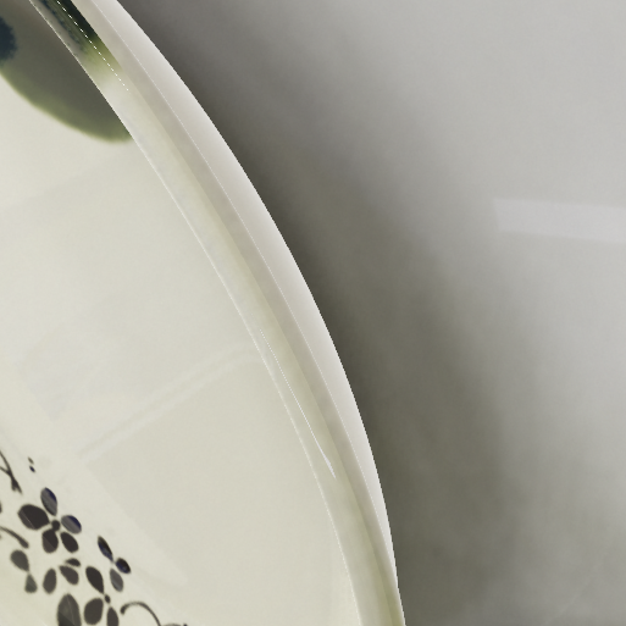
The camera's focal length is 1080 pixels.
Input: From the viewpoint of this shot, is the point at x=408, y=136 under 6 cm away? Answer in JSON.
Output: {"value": false}
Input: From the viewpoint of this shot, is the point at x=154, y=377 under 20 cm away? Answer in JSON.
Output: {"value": true}
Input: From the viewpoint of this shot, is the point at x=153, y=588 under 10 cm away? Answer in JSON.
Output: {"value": false}
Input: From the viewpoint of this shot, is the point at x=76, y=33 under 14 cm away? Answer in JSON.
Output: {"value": true}
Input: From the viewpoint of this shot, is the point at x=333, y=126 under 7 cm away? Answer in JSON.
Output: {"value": false}
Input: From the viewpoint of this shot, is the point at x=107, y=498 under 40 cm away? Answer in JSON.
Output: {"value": true}
